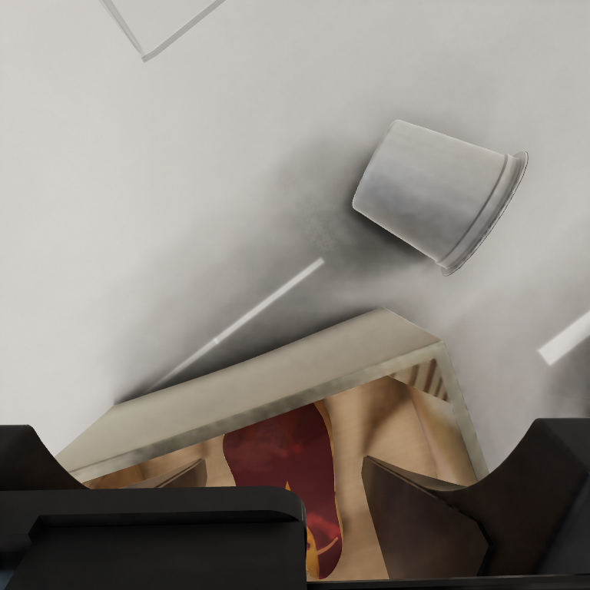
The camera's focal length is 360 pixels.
distance camera to the clear holder seen at (167,14) - 0.141 m.
3D dist the clear holder seen at (167,14) to the small white container seen at (411,187) - 0.117 m.
est. distance pixel (487,568) to pixel (91,349) - 0.161 m.
the small white container seen at (411,187) distance from lens - 0.123 m.
spatial distance pixel (419,545) to pixel (508,81) - 0.183 m.
pixel (247,296) z distance from camera - 0.163 m.
lens-to-pixel (41,250) distance - 0.159 m.
